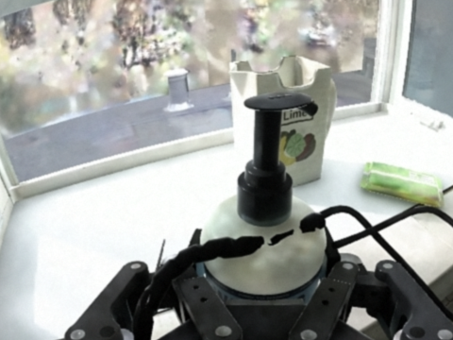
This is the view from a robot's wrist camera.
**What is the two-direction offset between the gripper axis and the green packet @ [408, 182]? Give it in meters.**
To center the green packet @ [408, 182] on the tool axis, the gripper moves 0.226 m to the right and 0.041 m down.

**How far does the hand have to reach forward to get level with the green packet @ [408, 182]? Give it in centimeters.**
Ignoring sideways offset, the green packet @ [408, 182] is ahead of the fingertips along the gripper's axis by 25.3 cm.

